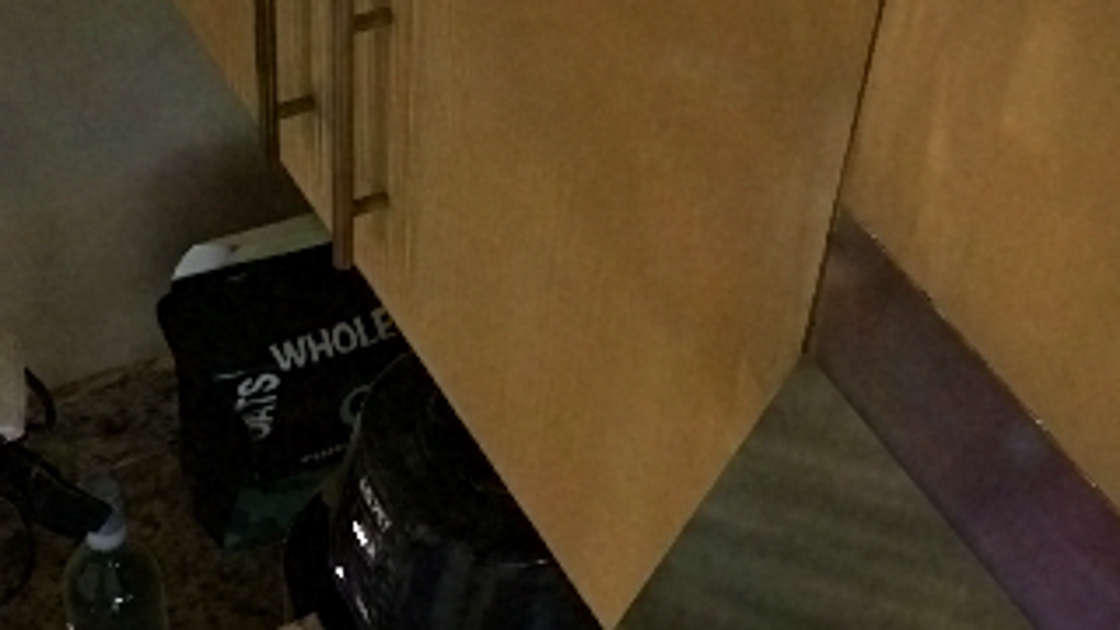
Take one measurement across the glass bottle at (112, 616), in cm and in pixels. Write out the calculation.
Real size ≈ 7.3 cm
Opposite edges: (67, 621), (167, 611)
Size in the image = √((167 − 67)² + (621 − 611)²) = 100 px
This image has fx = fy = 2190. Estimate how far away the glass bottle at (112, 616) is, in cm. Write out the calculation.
Distance from the camera = focal length × real size / size in the image = 2190 × 7.3 / 100 = 159.9 cm
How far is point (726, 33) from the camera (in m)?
0.834
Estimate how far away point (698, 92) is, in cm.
86.9
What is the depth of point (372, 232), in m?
1.269
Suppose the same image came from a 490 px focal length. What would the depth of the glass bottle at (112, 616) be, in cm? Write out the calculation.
Distance from the camera = focal length × real size / size in the image = 490 × 7.3 / 100 = 35.8 cm
